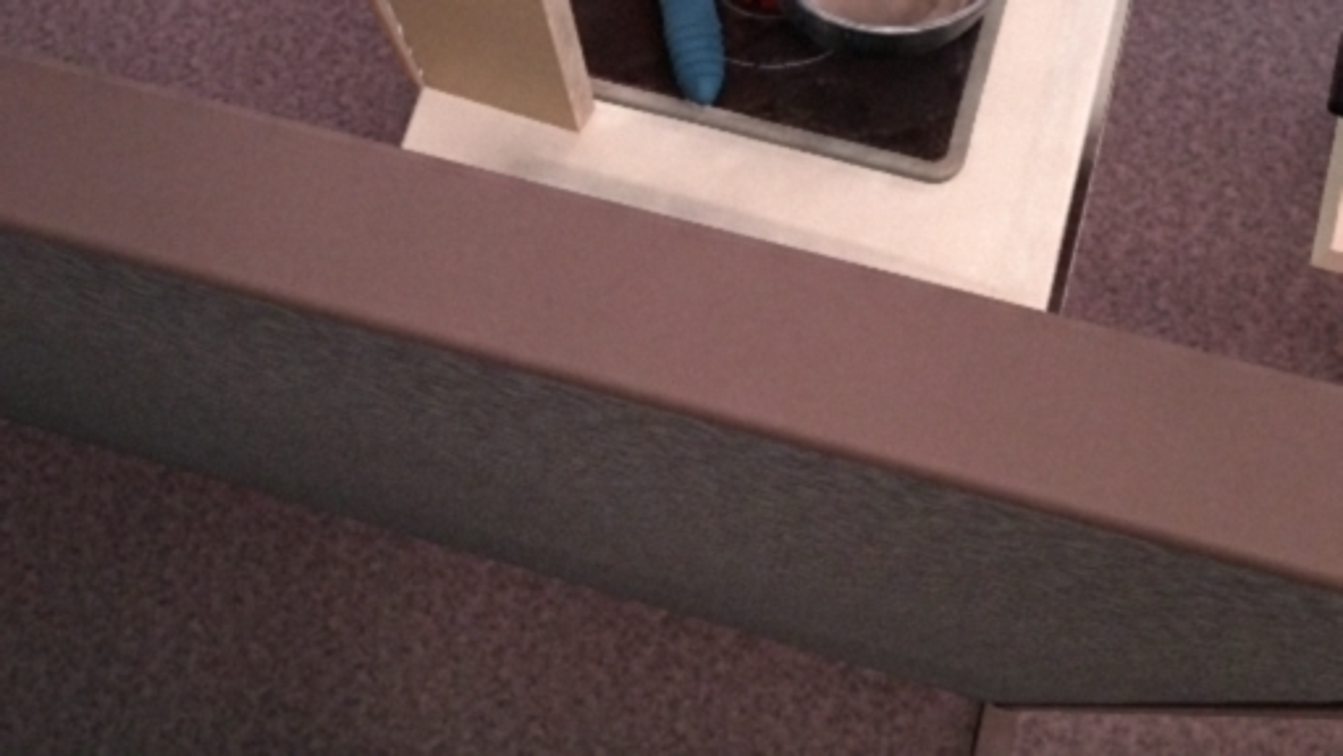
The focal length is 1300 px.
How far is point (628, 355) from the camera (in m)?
0.29
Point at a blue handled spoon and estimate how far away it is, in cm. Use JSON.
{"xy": [691, 61], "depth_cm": 54.6}
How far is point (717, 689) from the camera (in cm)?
112.4
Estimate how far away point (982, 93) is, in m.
0.55
